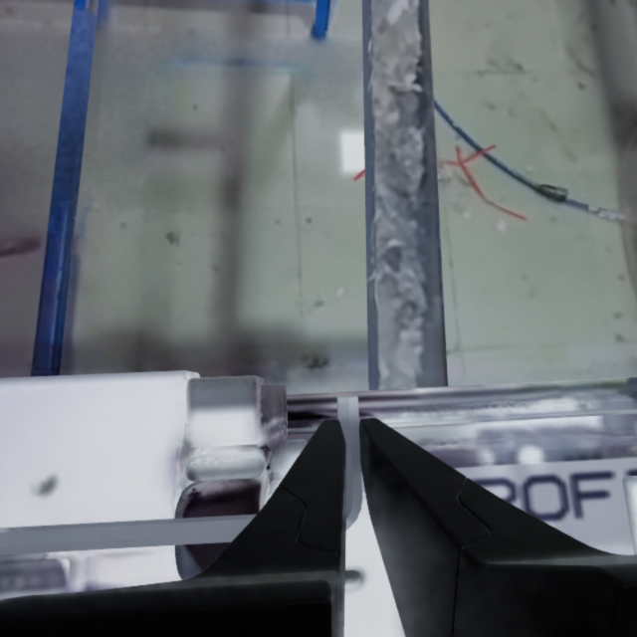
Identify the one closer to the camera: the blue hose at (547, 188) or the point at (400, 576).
the point at (400, 576)
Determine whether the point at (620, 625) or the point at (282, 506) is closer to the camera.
the point at (620, 625)
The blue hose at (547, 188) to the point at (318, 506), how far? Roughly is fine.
128 cm
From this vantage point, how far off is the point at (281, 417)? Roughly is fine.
15 cm
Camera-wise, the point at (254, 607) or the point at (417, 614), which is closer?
the point at (254, 607)
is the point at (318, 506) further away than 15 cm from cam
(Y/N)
N
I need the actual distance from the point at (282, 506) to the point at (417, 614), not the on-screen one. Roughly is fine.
3 cm
